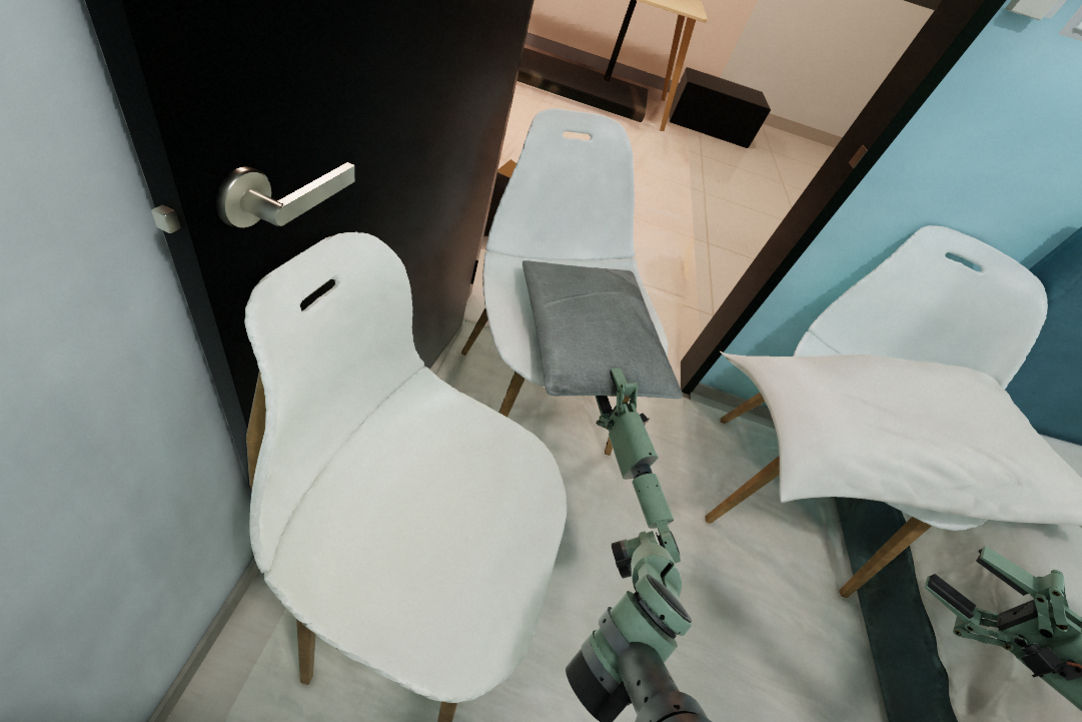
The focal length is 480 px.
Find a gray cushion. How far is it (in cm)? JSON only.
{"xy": [572, 325], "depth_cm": 103.6}
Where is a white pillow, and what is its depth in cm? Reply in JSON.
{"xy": [856, 441], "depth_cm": 87.8}
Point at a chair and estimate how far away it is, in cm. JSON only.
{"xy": [387, 551], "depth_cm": 71.1}
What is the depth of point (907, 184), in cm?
109.7
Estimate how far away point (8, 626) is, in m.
0.455
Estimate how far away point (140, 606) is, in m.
0.653
